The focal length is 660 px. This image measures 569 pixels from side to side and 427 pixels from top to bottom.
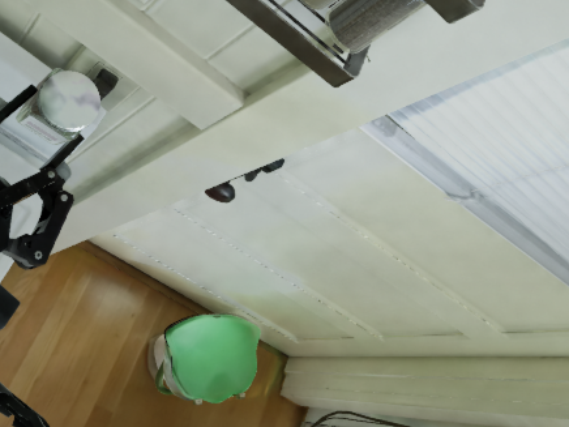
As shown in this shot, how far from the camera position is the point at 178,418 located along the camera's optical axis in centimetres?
189.4

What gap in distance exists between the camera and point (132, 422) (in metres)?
1.815

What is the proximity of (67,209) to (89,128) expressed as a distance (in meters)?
0.372

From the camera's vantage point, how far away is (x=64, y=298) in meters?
1.763

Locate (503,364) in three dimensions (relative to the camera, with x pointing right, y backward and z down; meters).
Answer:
(0.481, -1.479, 0.333)

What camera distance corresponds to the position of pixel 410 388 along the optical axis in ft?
5.504

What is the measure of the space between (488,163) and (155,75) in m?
0.443

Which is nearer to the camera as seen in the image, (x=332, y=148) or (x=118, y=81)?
(x=118, y=81)

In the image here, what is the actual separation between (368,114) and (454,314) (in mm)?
818

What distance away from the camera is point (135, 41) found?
2.313 ft

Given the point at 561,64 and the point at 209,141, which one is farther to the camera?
the point at 209,141

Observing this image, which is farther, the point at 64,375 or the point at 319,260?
the point at 64,375

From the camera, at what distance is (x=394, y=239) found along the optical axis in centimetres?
120.4

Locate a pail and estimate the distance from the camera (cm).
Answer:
[189, 361], 168.8 cm

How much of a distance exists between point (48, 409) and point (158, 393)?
307mm

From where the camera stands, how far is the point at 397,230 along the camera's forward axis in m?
1.170

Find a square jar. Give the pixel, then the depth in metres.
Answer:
(71,99), 0.460 metres

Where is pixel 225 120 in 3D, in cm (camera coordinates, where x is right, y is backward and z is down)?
(-7.1, -77.7, -11.0)

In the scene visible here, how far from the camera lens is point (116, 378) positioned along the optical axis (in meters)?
1.810
